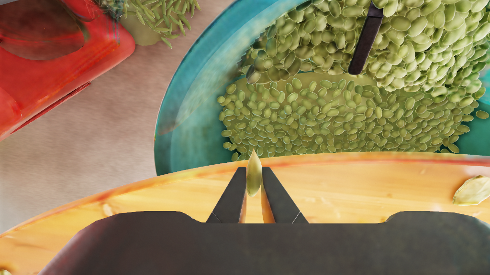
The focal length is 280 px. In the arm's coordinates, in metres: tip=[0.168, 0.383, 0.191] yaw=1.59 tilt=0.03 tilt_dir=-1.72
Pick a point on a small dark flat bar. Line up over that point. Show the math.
Small dark flat bar: at (363, 44)
Going straight down, the gripper lands at: (253, 45)
Offset right in the picture: about 0.101 m
Offset up in the picture: about 0.015 m
Picture right, in the arm's axes = (cos(yaw), sin(yaw)) = (cos(1.59), sin(1.59)) = (-0.019, 1.000)
Picture up, in the arm's axes = (-sin(yaw), cos(yaw)) = (-1.000, -0.019)
Move = offset right * picture right + offset up * picture up = 0.101 * (-0.019, 1.000) + 0.015 * (-1.000, -0.019) = (-0.017, 0.101) m
New position = tip + move = (0.168, 0.383) + (-0.017, 0.101) = (0.151, 0.484) m
Distance to move = sqrt((-0.017)^2 + 0.101^2) = 0.102 m
Lined up to begin with (within 0.02 m)? 0.102 >= 0.02, so no
